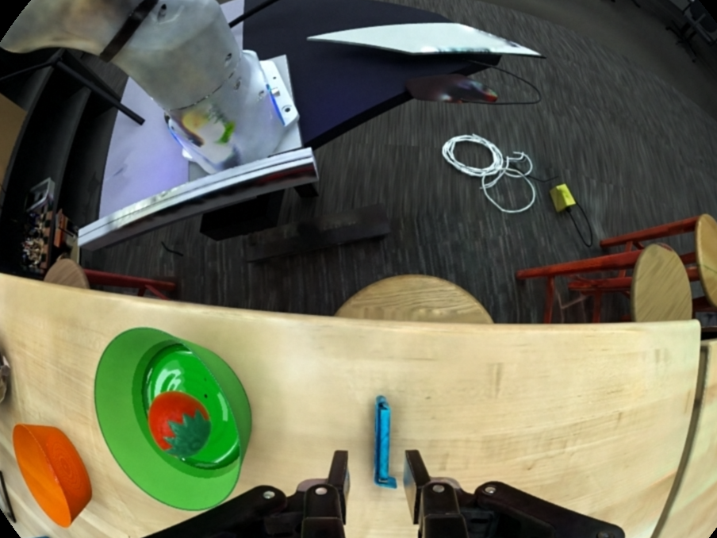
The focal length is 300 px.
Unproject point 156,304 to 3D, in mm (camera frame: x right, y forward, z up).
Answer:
(-155, 192, -26)

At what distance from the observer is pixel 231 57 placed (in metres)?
0.230

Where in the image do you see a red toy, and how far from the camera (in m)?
(182, 411), 0.144 m

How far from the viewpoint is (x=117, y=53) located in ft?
0.463

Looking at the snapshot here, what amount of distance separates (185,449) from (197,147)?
33.4cm

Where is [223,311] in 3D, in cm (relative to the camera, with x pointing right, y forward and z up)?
(-9.4, 19.0, -2.9)

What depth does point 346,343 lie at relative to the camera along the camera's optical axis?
7.24 inches

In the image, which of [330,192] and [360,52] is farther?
[330,192]

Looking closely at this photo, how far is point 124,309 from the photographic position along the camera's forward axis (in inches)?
7.56

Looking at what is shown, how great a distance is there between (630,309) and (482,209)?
2.550 feet

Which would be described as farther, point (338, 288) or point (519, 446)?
point (338, 288)

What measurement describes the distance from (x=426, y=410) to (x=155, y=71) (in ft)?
1.139

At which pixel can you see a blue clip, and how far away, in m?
(379, 460), 0.158 m

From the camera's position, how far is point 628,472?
15.1cm

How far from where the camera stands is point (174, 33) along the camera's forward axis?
157 mm

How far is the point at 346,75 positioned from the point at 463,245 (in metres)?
0.888

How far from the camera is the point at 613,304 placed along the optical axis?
107.3 centimetres

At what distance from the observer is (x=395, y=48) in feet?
1.269

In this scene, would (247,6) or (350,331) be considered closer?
(350,331)
